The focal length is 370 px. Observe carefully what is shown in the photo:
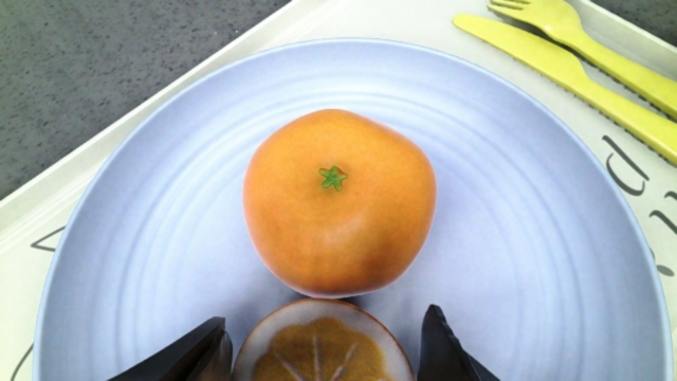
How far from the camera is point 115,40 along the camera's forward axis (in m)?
0.235

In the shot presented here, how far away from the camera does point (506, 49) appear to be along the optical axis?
210mm

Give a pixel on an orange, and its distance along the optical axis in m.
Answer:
[309, 187], 0.118 m

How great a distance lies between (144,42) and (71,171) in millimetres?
96

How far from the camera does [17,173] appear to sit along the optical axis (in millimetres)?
199

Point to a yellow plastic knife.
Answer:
(650, 131)

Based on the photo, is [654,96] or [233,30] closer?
[654,96]

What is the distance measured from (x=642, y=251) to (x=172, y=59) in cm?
25.0

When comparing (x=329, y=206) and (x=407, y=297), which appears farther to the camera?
(x=407, y=297)

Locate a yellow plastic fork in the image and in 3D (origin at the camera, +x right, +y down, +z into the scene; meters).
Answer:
(563, 15), at (0.123, -0.096, 0.205)

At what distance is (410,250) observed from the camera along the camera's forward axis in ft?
0.403

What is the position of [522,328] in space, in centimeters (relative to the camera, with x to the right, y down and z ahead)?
(7.3, 5.5, 14.9)

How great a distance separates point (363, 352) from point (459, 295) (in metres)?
0.060

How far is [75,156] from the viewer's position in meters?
0.184

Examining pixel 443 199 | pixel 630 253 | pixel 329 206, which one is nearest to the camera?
pixel 329 206

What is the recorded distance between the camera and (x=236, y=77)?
7.08 inches

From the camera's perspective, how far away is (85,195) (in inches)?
5.96

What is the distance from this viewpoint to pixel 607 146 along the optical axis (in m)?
0.186

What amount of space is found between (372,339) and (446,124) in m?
0.113

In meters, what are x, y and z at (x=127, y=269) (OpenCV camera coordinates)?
(-0.090, 0.034, 0.160)
